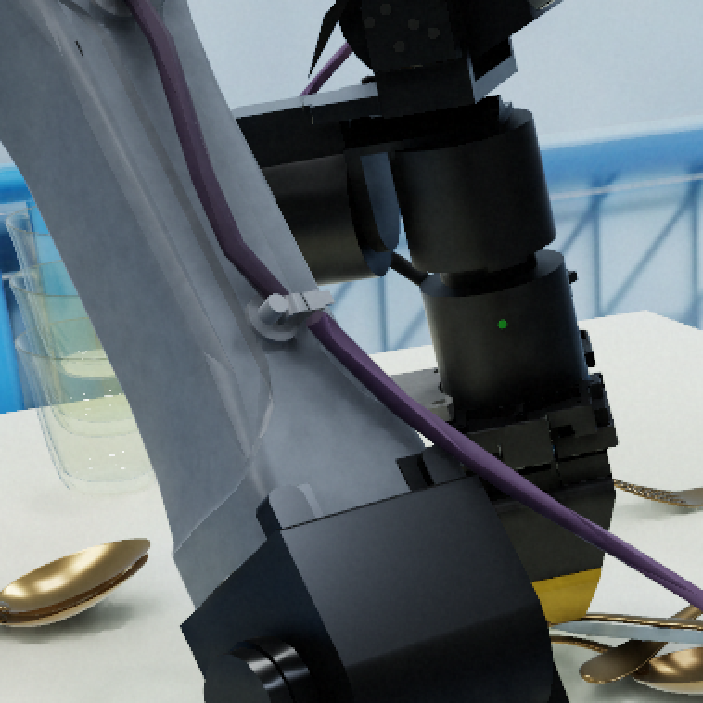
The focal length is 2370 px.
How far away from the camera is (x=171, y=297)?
2.060 ft

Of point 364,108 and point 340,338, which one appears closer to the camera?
point 340,338

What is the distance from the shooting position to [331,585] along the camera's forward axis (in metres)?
0.592

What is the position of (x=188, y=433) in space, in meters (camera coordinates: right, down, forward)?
(-0.043, 0.022, 0.627)

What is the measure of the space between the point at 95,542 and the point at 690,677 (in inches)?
12.65

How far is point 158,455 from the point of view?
2.110 ft

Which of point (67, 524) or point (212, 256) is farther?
point (67, 524)

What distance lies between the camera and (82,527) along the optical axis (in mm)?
1144

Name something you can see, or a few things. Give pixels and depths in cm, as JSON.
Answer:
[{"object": "copper spoon", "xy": [67, 585], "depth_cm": 103.8}]

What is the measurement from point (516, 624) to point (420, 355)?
32.23 inches

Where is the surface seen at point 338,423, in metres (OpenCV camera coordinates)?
(-0.003, 0.019, 0.624)

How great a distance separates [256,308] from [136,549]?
0.430m

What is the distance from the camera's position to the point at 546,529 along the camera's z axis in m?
0.903

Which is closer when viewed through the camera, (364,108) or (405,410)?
(405,410)

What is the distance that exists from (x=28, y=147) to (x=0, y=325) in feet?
3.542

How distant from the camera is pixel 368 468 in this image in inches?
24.46

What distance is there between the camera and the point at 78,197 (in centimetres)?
65.2

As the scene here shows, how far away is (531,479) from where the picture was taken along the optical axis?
0.902m
